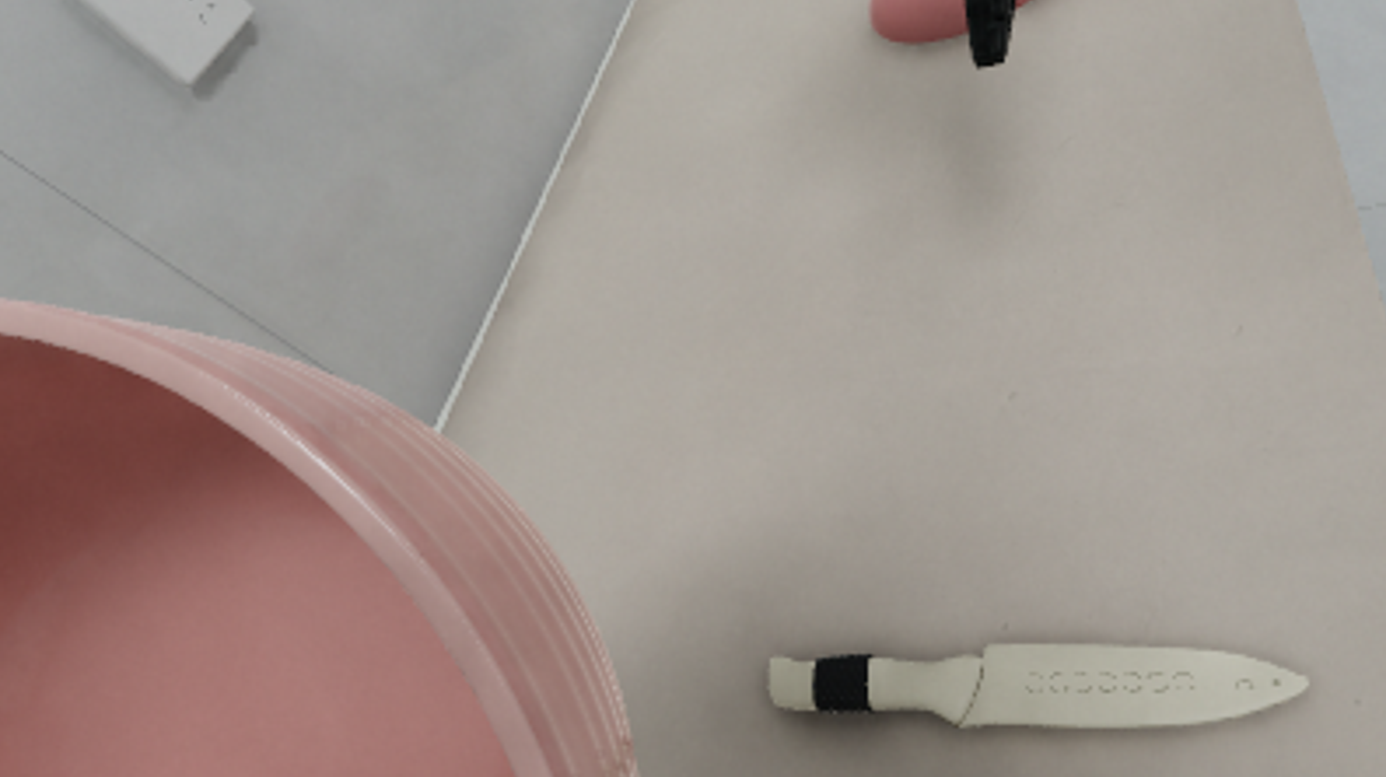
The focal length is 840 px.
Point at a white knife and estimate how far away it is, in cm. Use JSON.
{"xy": [1230, 691], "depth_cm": 28.6}
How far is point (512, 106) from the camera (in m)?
0.806
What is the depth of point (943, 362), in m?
0.439
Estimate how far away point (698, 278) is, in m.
0.603
